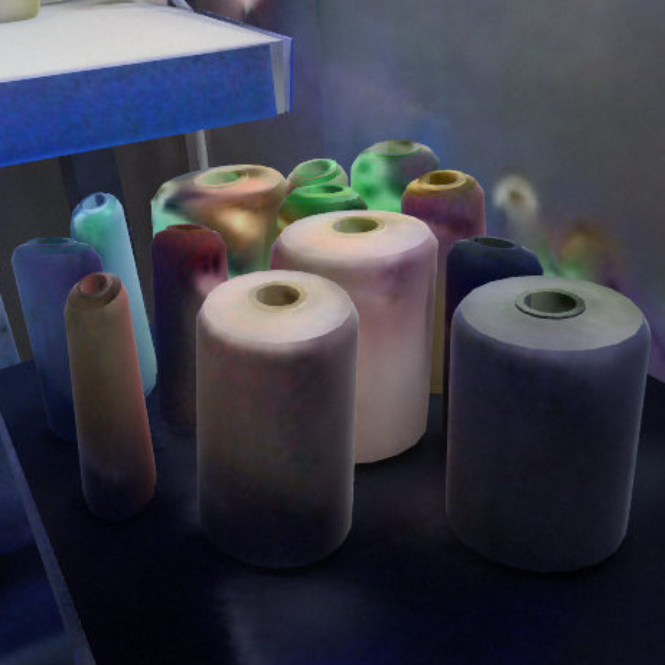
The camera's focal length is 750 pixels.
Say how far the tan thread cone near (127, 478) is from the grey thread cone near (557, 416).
roughly 16.6 centimeters
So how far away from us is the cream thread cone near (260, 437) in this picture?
roughly 24.8 centimeters
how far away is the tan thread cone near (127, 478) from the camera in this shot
roughly 29.4 centimeters
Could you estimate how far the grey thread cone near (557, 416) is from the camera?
roughly 22.9 centimeters
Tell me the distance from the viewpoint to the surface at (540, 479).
roughly 24.3 centimeters
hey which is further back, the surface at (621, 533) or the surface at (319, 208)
the surface at (319, 208)
